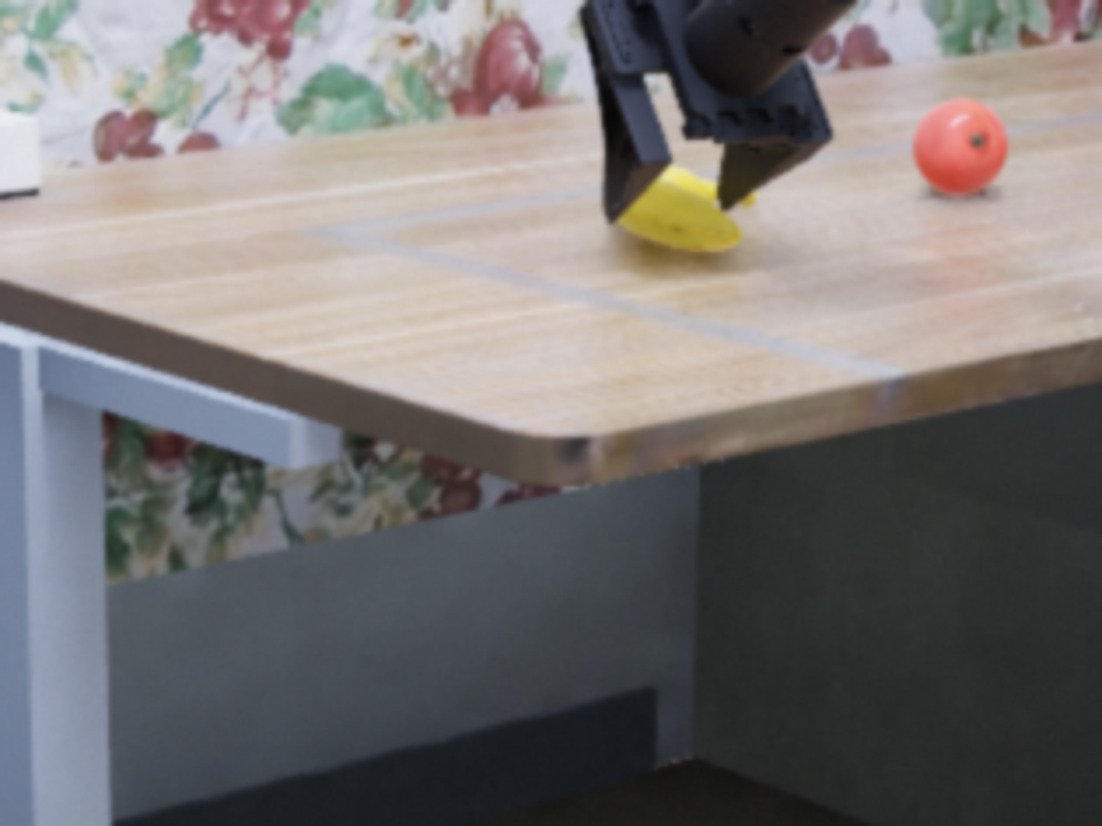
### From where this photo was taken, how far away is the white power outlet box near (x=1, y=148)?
2.29 metres

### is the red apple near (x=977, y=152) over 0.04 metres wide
Yes

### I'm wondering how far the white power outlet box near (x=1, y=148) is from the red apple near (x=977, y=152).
0.58 metres

